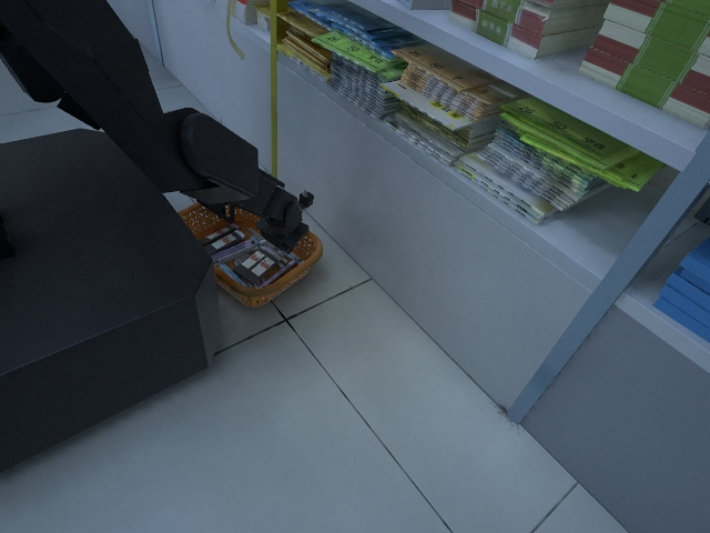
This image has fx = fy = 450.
What's the range from the camera to the orange plastic basket at (293, 272)?
Answer: About 100.3 centimeters
Straight-line distance, the spot at pixel (691, 314) to the orange plastic basket at (293, 272)?
Answer: About 70.8 centimeters
Which object, the green pack at (365, 58) or the spot at pixel (691, 314), has more distance to the camera?
Answer: The green pack at (365, 58)
what is distance of the spot at pixel (531, 388) to the camera
Answer: About 82.6 centimeters
Which is more close to camera, the spot at pixel (265, 150) or the spot at pixel (700, 107)?
Answer: The spot at pixel (700, 107)
How far apart are the spot at pixel (194, 229) and the green pack at (365, 58) in real space, point to point?
Answer: About 58.6 centimeters
From where this photo was taken, how far away is the spot at pixel (269, 483)?
Answer: About 76.6 centimeters
